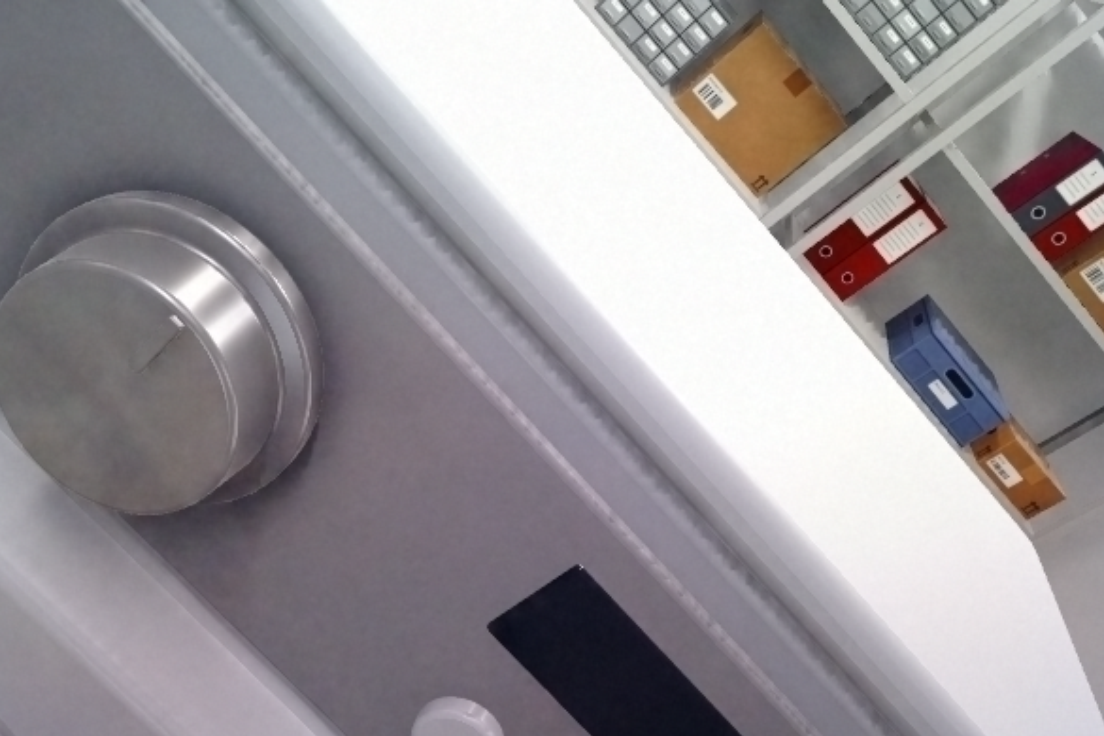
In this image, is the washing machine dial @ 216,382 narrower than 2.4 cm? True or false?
False

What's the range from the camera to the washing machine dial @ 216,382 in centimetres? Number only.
13.6

